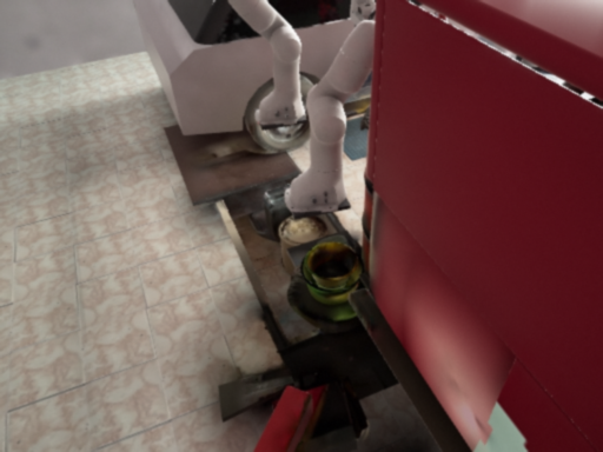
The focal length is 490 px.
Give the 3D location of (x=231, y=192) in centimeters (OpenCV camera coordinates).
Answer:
(-45.7, -21.9, 319.0)

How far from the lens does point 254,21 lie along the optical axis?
1.856 meters

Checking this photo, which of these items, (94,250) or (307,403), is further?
(94,250)

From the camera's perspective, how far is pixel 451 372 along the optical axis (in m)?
1.265

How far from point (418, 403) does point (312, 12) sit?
2.397 m

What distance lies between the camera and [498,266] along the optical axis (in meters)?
0.945

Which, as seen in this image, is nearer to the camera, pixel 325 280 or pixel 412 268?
pixel 412 268

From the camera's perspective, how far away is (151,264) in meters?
2.750

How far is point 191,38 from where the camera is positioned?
293.8 cm

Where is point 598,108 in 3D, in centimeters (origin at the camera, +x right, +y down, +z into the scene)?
(39.3, -15.5, 64.6)

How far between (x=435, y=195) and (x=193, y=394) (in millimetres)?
1540

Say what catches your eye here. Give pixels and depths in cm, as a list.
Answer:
- red rectangular block (289, 429): 179.7 cm

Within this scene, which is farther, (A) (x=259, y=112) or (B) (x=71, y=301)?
(B) (x=71, y=301)

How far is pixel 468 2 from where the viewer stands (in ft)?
2.726

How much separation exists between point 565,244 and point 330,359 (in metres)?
1.615

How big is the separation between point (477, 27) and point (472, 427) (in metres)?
0.956

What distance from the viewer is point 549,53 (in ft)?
2.286

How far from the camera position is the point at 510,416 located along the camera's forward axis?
106.0 cm
